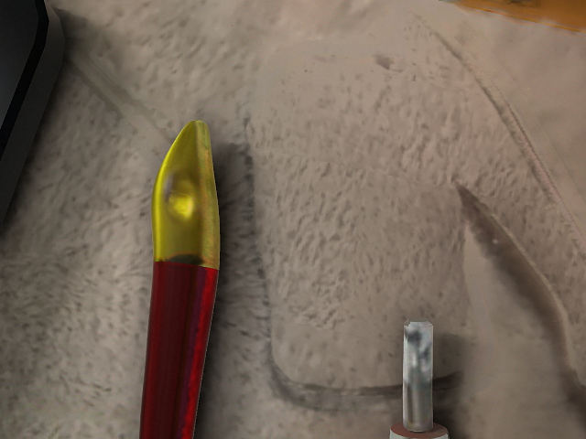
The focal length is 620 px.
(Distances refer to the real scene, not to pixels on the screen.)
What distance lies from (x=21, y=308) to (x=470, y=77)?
0.150 metres

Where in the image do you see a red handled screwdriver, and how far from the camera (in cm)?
(413,397), 16.6 cm

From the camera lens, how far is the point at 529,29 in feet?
0.636

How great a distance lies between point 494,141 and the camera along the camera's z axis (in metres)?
0.190

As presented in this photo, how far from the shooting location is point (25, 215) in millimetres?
180

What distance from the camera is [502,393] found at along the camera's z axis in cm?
18.3

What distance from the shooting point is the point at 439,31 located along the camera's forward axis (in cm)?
19.2

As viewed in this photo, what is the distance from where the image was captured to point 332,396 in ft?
0.590

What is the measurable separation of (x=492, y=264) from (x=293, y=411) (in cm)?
7.3

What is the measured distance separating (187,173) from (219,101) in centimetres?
3.1

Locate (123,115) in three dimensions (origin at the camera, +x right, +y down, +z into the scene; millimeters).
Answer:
(-51, -31, 185)

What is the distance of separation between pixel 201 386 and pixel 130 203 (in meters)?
0.057

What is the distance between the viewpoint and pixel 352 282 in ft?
0.602

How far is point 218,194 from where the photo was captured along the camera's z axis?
0.605 ft

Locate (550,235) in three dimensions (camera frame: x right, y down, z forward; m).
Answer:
(0.078, 0.005, 0.188)
